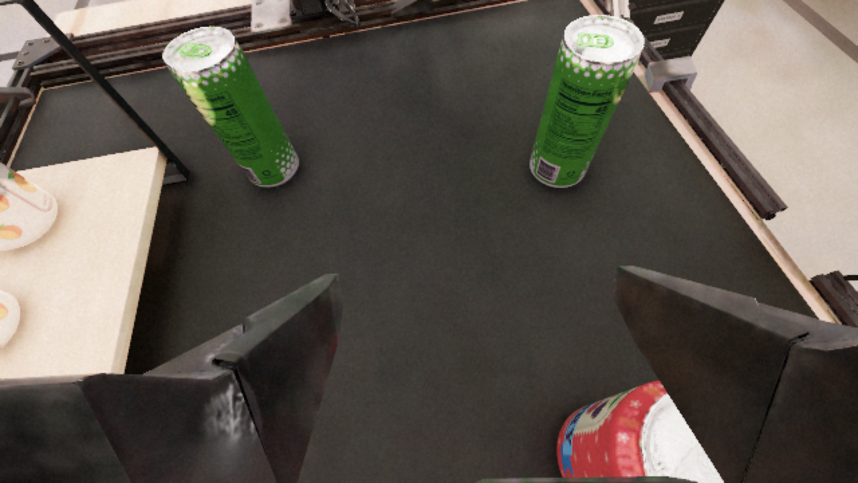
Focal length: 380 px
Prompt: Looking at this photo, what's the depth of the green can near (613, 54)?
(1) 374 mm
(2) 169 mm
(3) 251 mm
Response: 3

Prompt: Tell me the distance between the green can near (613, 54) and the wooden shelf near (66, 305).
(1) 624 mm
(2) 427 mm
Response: 2

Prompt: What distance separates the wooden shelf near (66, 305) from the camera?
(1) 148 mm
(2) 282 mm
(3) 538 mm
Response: 2

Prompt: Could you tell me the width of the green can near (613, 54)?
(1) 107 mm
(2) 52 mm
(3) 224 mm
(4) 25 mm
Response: 2

